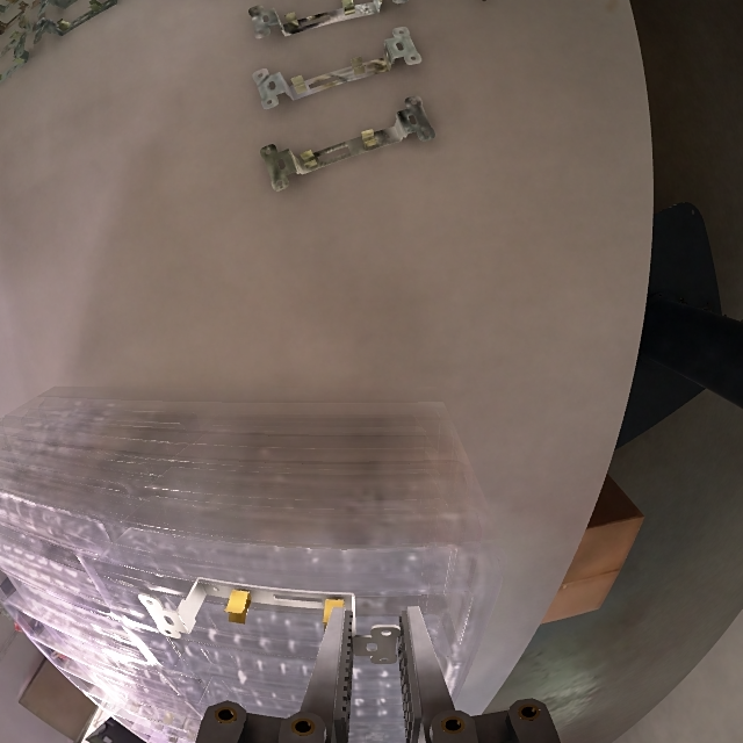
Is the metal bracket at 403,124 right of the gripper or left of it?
Right

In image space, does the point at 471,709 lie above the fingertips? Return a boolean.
False

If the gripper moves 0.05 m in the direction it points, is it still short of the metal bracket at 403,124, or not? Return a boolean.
True

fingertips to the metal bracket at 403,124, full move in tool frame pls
Right: 0.017 m; up: 0.245 m; forward: 0.076 m

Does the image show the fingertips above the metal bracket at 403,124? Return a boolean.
False

